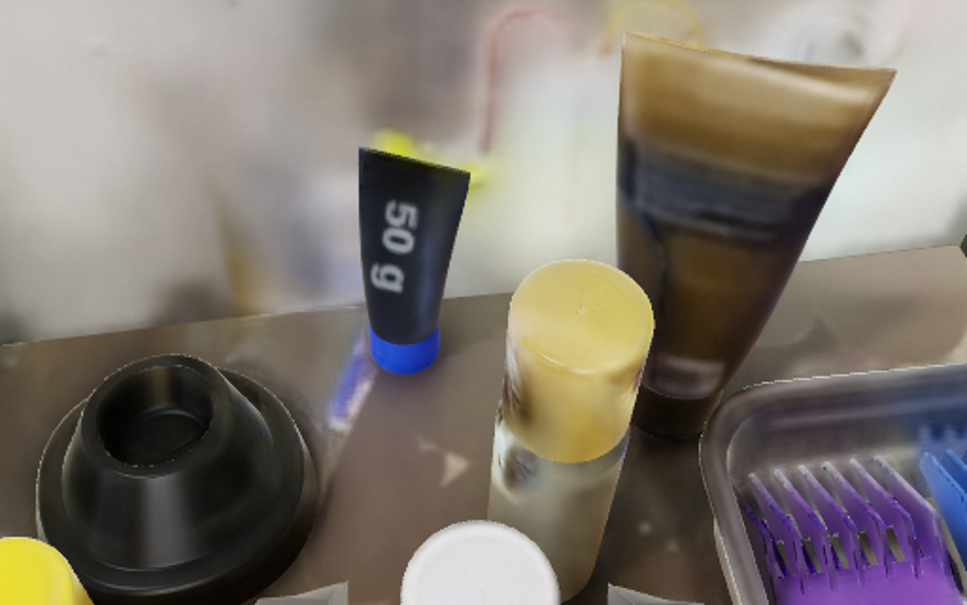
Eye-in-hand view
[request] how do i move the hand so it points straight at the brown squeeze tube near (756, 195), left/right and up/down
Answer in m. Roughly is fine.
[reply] Right by 0.07 m and up by 0.08 m.
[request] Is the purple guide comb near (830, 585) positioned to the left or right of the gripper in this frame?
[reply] Right.
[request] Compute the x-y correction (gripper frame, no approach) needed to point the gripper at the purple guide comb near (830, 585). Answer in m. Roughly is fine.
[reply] Right by 0.09 m and down by 0.02 m.
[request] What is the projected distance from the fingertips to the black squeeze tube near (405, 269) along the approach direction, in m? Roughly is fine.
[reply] 0.10 m.
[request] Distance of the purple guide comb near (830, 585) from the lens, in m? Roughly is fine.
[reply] 0.30 m.
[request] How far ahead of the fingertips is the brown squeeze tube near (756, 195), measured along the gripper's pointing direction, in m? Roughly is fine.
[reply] 0.05 m.
